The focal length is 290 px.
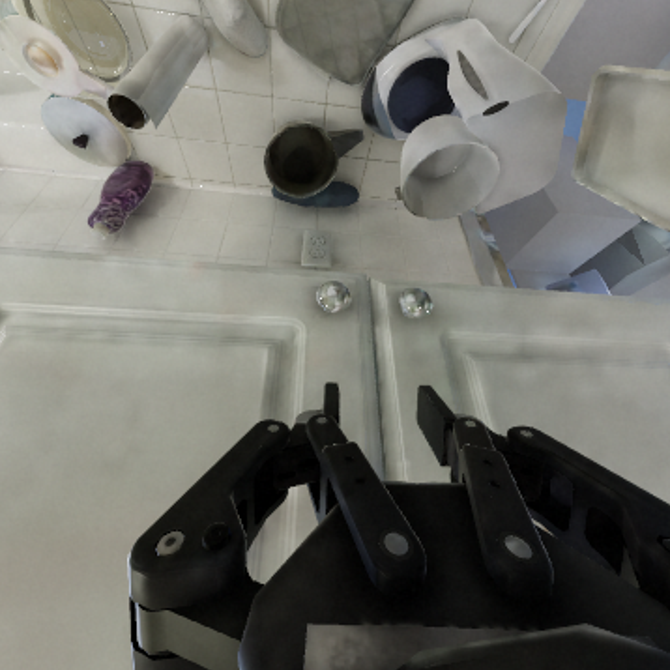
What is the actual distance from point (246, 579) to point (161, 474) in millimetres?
164

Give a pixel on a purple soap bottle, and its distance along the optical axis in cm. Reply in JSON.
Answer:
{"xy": [103, 221], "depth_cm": 56.1}

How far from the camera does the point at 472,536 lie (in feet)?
0.258

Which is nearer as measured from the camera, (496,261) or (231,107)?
(231,107)

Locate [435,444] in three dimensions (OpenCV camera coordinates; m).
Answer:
(0.045, 0.045, 0.143)

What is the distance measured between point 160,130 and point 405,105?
538 mm

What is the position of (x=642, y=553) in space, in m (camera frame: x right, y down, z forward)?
(0.069, 0.047, 0.077)

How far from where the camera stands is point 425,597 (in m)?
0.065

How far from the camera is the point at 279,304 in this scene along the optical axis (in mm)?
263

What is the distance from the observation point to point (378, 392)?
255 millimetres

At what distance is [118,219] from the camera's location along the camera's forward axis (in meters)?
0.575

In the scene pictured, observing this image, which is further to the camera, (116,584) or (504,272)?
(504,272)

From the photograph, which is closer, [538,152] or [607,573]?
[607,573]

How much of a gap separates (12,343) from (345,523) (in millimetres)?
288

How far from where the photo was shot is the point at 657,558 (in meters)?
0.074

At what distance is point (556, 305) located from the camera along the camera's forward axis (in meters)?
0.310

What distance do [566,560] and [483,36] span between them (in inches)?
23.24

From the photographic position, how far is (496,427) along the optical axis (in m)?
0.250
